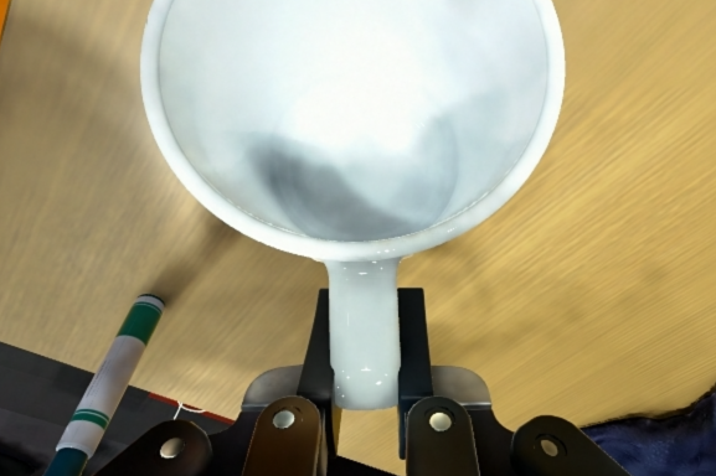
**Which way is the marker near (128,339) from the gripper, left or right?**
left

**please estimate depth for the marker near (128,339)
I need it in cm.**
27.1

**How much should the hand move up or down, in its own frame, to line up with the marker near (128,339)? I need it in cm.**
down 10.4

